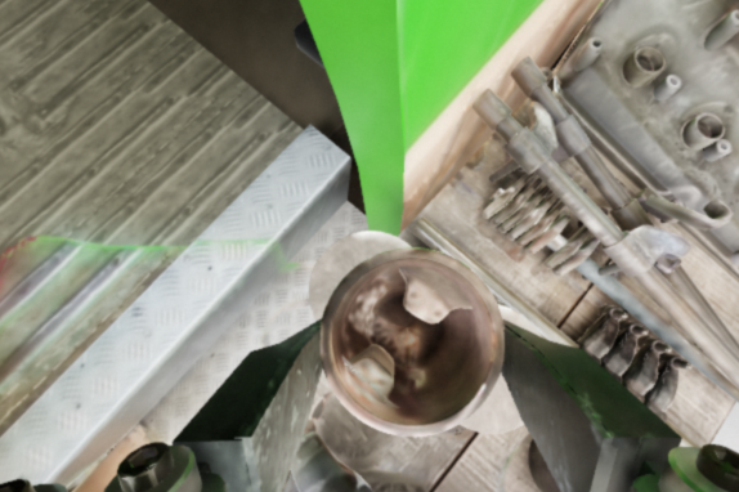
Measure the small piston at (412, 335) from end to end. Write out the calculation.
True span ≈ 5.6 cm
Endpoints: (412, 247), (412, 436)
Span in the image = 436 - 247 = 189 px
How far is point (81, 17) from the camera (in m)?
0.44
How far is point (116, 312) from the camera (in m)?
0.36
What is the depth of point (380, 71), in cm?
12.7
